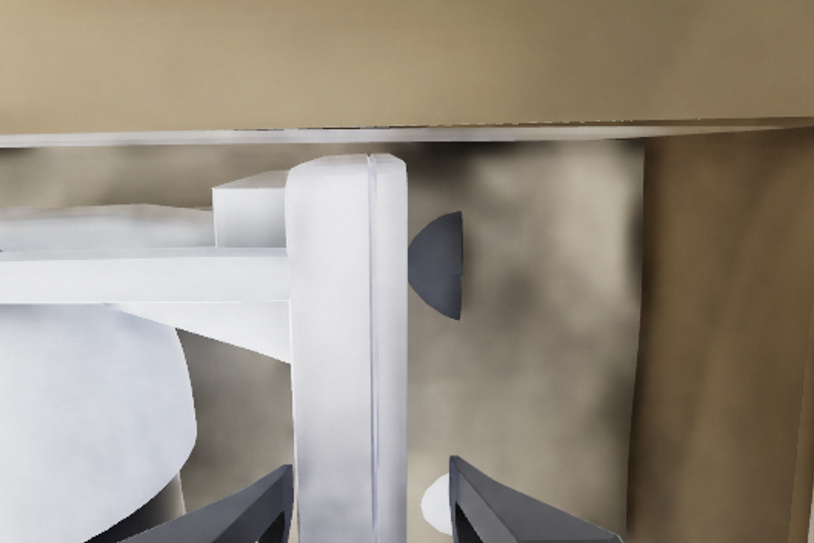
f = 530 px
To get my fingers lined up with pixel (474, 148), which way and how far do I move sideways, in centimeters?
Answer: Right 4.3 centimeters.
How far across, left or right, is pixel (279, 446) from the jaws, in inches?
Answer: Left 1.8 inches.
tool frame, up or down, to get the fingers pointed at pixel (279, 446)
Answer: Down.
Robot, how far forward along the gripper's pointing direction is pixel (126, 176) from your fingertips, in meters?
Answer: 0.079 meters.
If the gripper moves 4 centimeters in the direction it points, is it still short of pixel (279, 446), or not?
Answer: Yes.
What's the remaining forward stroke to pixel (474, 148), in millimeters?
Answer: 83 millimeters.
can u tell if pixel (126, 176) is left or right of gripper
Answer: Left.
